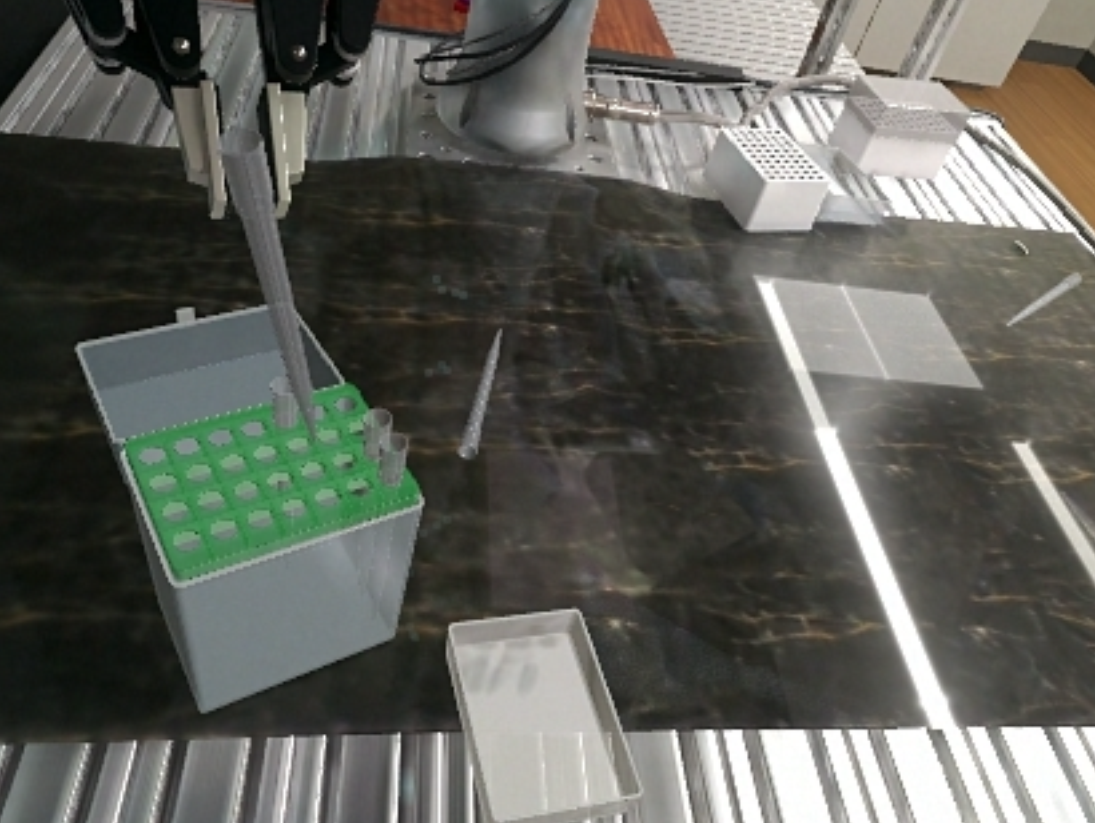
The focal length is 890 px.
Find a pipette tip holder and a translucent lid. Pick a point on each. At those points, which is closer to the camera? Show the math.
Pipette tip holder: pixel (169, 455), depth: about 42.4 cm
Translucent lid: pixel (570, 749), depth: about 49.7 cm
Comparison: 42.4 < 49.7
Answer: pipette tip holder
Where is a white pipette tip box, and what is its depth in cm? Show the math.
Position in the image: (765, 199)
Opposite edges: (705, 180), (873, 180)
Span in the image = 873 - 705 = 168 px
Real span: about 18.5 cm
Depth = focal length * real span / span in the image = 890 * 18.5 / 168 = 98.0 cm
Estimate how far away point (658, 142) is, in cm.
103.3
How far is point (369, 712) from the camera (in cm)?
49.6
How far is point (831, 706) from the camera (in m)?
0.544
